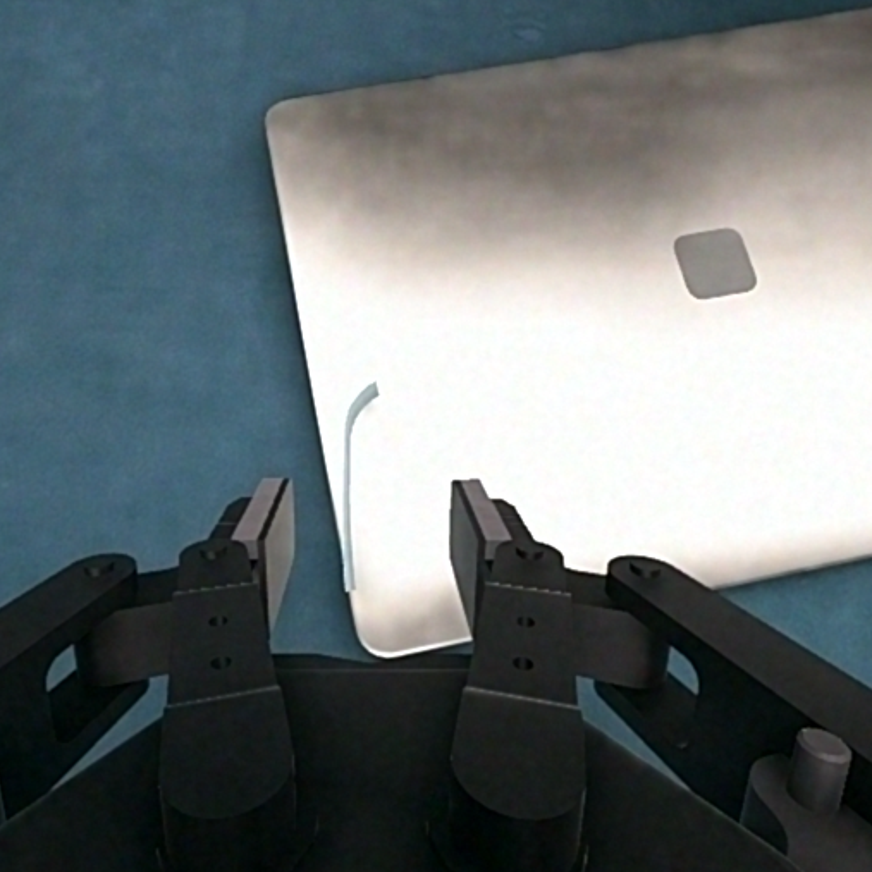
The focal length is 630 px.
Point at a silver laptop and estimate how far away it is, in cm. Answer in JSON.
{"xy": [583, 331], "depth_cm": 22.3}
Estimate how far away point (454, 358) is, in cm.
22.0
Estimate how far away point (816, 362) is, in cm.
22.1
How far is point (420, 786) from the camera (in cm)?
6.5
